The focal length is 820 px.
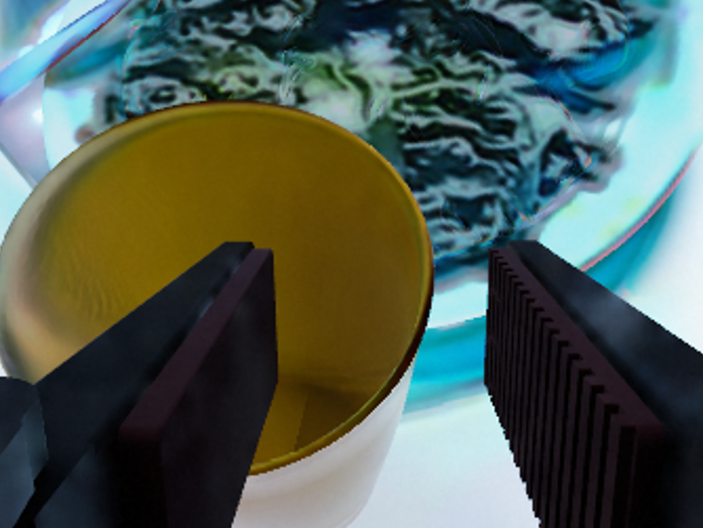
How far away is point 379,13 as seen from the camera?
294 millimetres

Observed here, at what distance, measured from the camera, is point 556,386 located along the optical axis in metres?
0.077

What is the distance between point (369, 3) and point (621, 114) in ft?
0.311

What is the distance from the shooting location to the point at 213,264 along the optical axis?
0.354ft

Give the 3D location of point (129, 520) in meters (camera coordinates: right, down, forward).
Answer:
(-0.016, 0.019, 0.057)

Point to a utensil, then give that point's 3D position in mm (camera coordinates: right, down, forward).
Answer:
[91, 22], at (-97, -89, 321)

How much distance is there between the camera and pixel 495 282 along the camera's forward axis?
0.383 feet

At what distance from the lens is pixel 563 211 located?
25.5cm

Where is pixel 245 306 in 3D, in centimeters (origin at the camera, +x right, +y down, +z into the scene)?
(-1.2, 0.5, 9.5)

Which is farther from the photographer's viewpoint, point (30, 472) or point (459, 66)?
point (459, 66)

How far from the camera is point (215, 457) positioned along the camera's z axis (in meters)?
0.076

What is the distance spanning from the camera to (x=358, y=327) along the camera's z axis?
0.204 metres

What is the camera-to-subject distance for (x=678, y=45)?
278 millimetres

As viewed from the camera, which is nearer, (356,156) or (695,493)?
(695,493)

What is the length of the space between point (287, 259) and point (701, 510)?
0.154m

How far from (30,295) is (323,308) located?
7.9 cm

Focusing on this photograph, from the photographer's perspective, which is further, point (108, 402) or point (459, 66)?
point (459, 66)

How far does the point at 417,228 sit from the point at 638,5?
0.193m
